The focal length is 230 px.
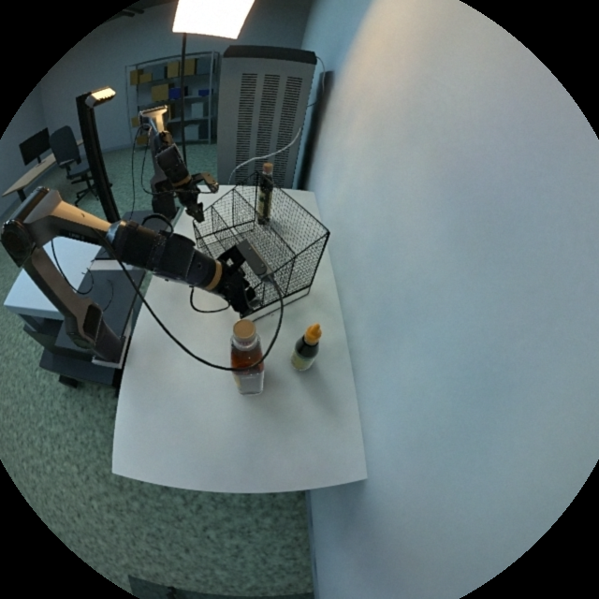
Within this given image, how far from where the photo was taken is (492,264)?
0.658 feet

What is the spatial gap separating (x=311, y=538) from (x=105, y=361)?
1171 millimetres

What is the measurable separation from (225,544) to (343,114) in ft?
6.494

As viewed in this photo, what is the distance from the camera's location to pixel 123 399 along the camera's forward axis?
0.419 m

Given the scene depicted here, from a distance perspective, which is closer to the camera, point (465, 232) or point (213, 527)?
point (465, 232)

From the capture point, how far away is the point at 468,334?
236 mm

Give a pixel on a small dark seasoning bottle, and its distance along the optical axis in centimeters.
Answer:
(305, 352), 47.8 centimeters

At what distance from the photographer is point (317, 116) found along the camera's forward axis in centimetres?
106.9

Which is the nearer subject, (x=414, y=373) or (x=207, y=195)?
(x=414, y=373)

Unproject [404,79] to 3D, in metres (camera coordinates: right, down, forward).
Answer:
(0.222, -0.464, 0.299)

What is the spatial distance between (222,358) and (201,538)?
3.594ft

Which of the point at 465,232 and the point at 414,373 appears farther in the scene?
the point at 414,373

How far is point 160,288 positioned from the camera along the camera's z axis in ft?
2.048

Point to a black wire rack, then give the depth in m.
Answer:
(288,303), 0.667 m

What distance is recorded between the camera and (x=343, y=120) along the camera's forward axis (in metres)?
0.676

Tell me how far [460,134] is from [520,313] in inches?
9.89

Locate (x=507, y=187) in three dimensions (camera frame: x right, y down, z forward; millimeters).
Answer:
(231, -124, 164)

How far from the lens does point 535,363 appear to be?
0.447 ft

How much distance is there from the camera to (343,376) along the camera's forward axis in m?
0.565
